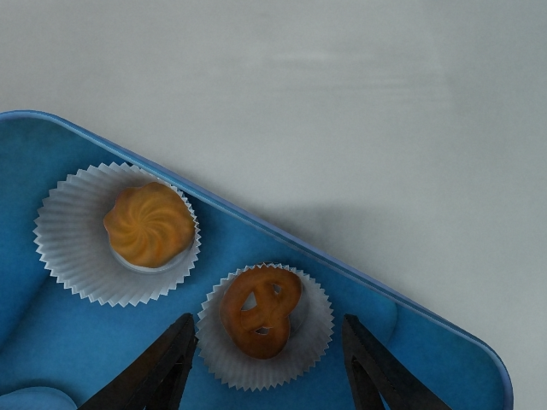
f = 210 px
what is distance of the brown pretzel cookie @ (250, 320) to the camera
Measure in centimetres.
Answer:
10.4 centimeters
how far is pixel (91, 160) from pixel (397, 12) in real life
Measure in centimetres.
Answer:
19.4 centimeters
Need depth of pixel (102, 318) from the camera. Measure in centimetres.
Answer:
10.9 centimeters
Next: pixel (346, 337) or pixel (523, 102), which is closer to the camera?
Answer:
pixel (346, 337)
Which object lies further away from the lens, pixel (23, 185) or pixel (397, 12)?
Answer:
pixel (397, 12)
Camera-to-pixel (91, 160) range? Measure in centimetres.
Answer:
9.6 centimeters
